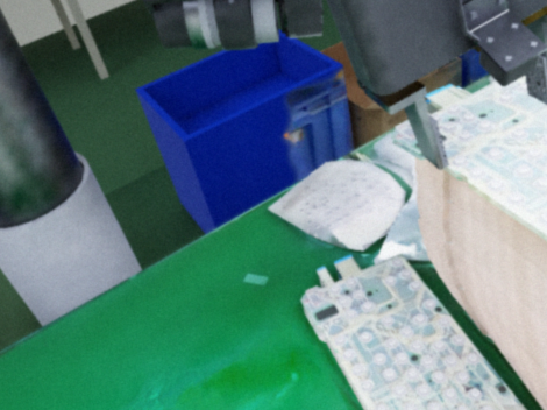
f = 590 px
Q1. Kindly provide the distance between the spot at pixel [363, 135] and the whitish curved sheet located at [322, 190]. I need it in cm. Number only.
A1. 112.4

Q2. Kindly provide the distance between the spot at pixel [357, 338] and the spot at pixel [425, 186]. I need it in cm. Number only.
A2. 17.2

Q3. Kindly provide the distance between the spot at pixel [220, 181] and the spot at pixel [179, 145]. I need it in cm. Number only.
A3. 15.0

Q4. Kindly provide the distance between the spot at pixel [102, 233] and the spot at pixel [361, 205]. I need it in cm. Number only.
A4. 37.9

Q5. What depth would a depth sensor at the camera report for the whitish curved sheet located at [322, 190]? I need it in cm. Number only.
A5. 77.7

Q6. Depth of the spot at pixel [361, 205] from the viewer? I need it in cm. Number only.
A6. 74.4

